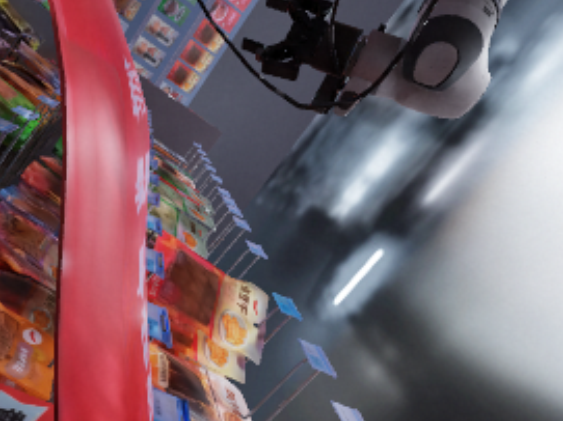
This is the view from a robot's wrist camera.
camera to pixel [88, 88] distance pls
=> 72 mm
What depth would a depth sensor at the camera report for the large red packet at [96, 413]?
=> 81 mm
Work out how far pixel [117, 401] is from the camera's viewpoint.
=> 90 mm
